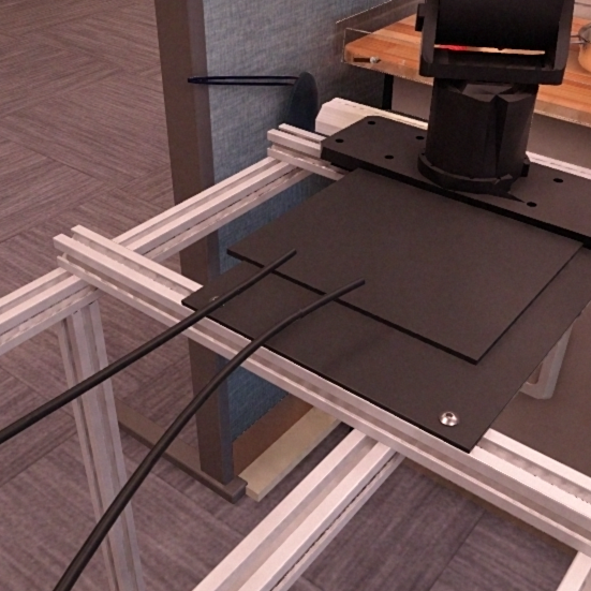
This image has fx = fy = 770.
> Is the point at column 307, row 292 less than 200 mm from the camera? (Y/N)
N
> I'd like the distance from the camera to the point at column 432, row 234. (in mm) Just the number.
441
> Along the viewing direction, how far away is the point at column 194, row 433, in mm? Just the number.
1057
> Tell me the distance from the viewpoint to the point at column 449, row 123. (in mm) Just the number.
459
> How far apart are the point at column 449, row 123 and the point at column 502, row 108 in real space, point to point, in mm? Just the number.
31
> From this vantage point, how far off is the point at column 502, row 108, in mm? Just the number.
444
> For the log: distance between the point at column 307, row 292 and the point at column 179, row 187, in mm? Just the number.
382
